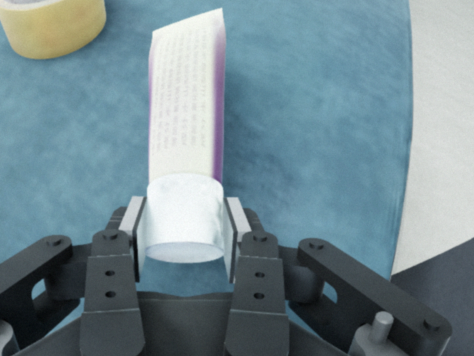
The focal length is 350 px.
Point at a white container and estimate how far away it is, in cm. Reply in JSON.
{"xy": [196, 146], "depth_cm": 15.3}
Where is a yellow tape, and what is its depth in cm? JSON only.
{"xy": [55, 11], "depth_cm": 22.3}
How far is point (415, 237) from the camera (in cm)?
98.2
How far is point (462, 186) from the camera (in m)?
1.076
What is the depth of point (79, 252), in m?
0.113
